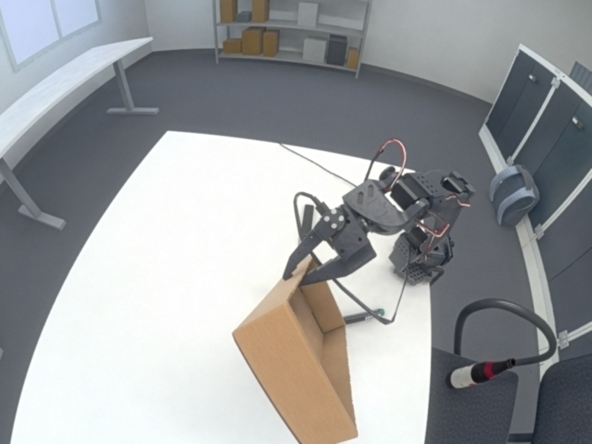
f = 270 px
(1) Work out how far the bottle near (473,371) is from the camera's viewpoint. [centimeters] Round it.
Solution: about 50 centimeters
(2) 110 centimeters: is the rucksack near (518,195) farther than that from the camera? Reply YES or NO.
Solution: YES
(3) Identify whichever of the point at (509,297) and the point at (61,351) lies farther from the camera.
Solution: the point at (509,297)
